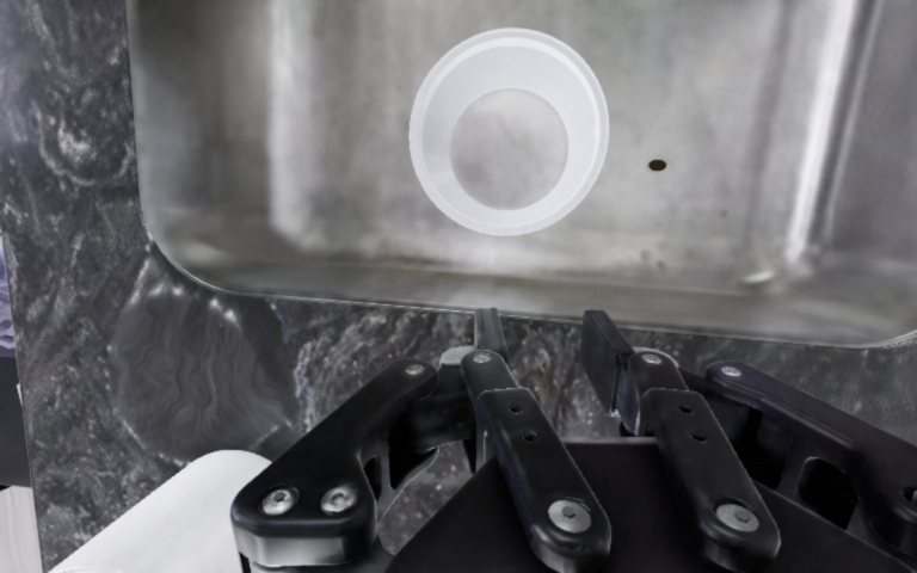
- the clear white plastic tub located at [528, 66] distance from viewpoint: 29 cm
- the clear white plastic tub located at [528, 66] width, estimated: 12 cm
